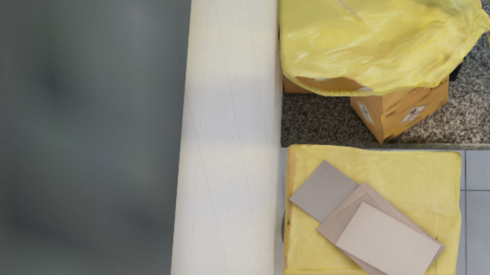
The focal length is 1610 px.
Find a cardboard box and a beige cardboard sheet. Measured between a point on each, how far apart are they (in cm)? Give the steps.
Cardboard box: at (437, 95), depth ~ 458.4 cm
Beige cardboard sheet: at (401, 242), depth ~ 441.6 cm
Offset across the image ~ 42.6 cm
Depth offset = 458.4 - 441.6 = 16.8 cm
Straight-line distance = sqrt(offset across the image**2 + depth offset**2) = sqrt(42.6**2 + 16.8**2) = 45.8 cm
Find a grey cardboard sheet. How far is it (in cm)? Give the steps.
Pixel: (323, 188)
Opposite edges: (307, 177), (339, 205)
Size in pixels = sqrt((339 - 307)**2 + (205 - 177)**2) = 43 px
Actual size ~ 12.0 cm
Depth = focal length * actual size / size in pixels = 1610 * 12.0 / 43 = 449.3 cm
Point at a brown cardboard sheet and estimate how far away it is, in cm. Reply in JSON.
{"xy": [347, 209], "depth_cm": 445.0}
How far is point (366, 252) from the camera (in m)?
4.39
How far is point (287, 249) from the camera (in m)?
4.42
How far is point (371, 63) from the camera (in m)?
4.31
